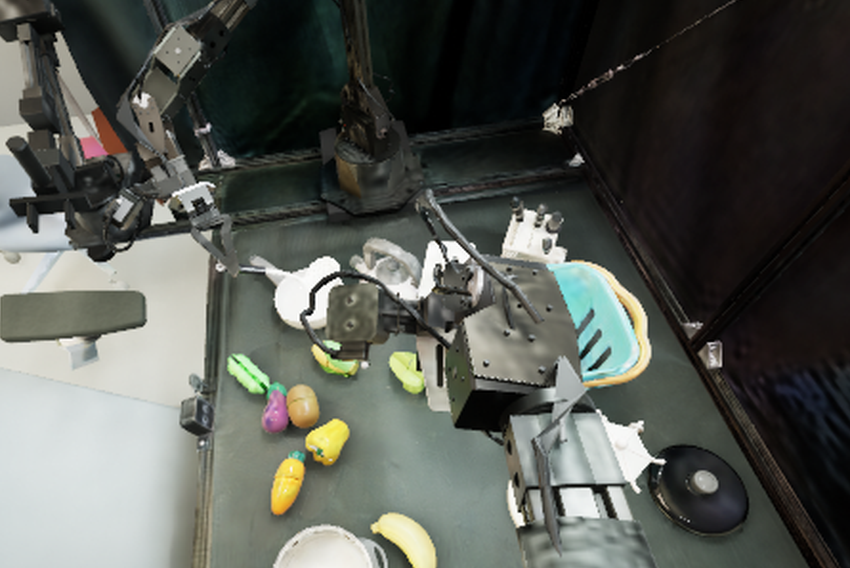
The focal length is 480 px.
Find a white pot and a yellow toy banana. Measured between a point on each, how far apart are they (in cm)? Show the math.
White pot: pixel (346, 567), depth ≈ 60.1 cm
Yellow toy banana: pixel (419, 540), depth ≈ 58.4 cm
Gap in the image plane ≈ 9.7 cm
Depth gap = 60.1 − 58.4 = 1.7 cm
Straight-line distance = √(gap in the image plane² + depth gap²) = √(9.7² + 1.7²) = 9.8 cm
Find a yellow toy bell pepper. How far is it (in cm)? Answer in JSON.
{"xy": [331, 435], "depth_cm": 65.4}
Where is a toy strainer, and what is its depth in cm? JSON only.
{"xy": [325, 261], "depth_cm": 73.0}
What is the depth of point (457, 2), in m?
0.854
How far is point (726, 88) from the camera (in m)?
0.617
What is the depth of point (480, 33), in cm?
89.0
